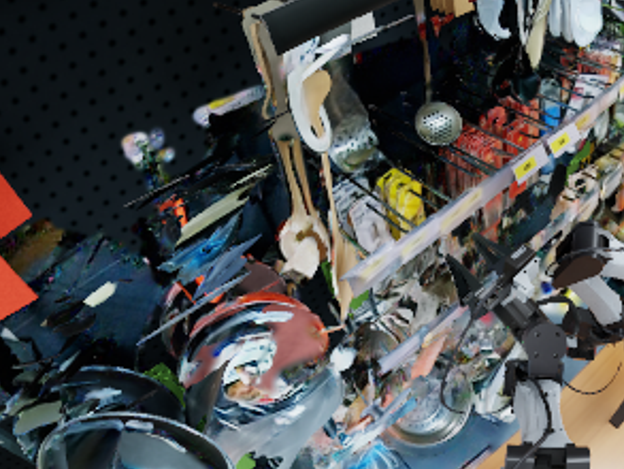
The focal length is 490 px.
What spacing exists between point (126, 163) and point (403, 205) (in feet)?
1.390

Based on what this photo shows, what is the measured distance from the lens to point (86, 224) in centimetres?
70.2

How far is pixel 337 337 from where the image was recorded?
1.229 meters

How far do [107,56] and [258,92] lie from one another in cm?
24.4

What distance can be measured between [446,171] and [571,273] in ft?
1.019

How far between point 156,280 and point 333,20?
1.940ft

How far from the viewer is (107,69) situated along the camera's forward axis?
59.5 centimetres

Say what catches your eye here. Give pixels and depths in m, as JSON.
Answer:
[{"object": "round kitchenware", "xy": [233, 412], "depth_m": 0.819}, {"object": "slotted skimmer", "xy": [450, 124], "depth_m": 0.744}]

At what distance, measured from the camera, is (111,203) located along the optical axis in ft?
2.322

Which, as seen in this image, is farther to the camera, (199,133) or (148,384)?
(148,384)

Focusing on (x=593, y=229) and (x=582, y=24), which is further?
(x=593, y=229)

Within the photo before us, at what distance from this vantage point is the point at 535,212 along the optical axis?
1463 millimetres

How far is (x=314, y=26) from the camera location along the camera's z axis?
381mm

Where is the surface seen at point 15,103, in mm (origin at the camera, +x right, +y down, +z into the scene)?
(-387, -166, 549)

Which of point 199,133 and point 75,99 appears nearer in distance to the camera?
point 75,99

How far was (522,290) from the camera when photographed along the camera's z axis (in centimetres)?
58.0

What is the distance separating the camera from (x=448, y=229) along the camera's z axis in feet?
2.122

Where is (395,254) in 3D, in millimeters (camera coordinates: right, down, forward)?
(104, 26, 616)
